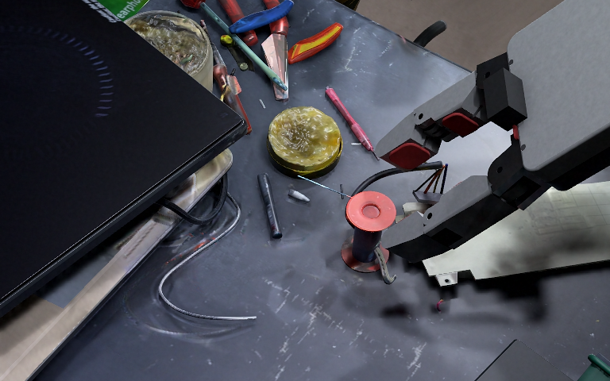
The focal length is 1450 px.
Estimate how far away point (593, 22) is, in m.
1.139
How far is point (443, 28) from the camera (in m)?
1.924
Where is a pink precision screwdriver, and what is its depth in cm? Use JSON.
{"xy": [337, 102], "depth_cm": 144.2}
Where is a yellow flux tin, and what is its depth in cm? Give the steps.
Location: (299, 129)
Edges: (266, 143), (342, 143)
Size in pixels = 342 - 266 = 76 px
Real size: about 7.5 cm
Depth = focal length * real size / size in pixels = 1450 * 7.5 / 76 = 143.1 cm
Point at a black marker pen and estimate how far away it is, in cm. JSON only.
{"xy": [264, 179], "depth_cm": 137.5}
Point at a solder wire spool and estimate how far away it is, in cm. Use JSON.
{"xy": [376, 206], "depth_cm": 129.3}
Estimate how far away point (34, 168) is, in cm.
122.7
